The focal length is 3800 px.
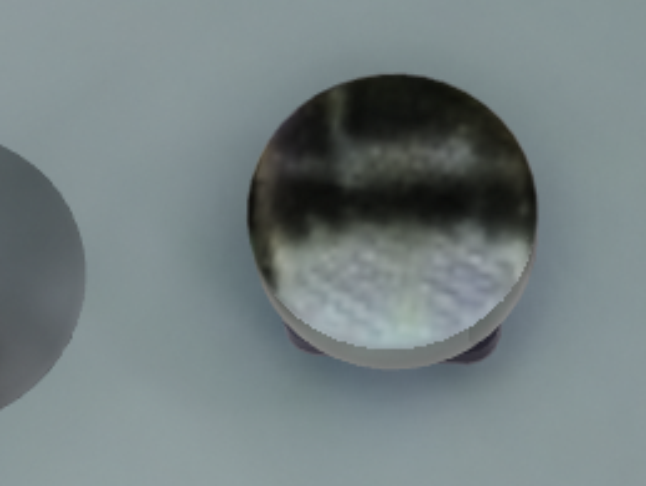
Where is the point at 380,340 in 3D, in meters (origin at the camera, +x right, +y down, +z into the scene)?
(0.012, 0.020, 0.796)

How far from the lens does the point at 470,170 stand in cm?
80.6

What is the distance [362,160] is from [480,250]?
0.032 m

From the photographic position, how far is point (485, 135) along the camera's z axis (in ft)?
2.653

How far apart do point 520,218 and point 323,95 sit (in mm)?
50

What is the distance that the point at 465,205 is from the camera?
80.4 centimetres

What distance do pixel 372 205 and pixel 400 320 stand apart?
2.6 centimetres

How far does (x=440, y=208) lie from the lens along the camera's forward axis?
2.639 feet

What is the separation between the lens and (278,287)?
0.802m

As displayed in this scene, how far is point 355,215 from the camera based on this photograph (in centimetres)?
80.5

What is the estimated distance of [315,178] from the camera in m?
0.808

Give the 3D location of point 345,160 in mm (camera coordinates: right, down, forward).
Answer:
(5, -17, 809)

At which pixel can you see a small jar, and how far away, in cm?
[420, 260], 80.1 cm

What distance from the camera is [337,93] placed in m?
0.814

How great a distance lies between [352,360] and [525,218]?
4.8 centimetres
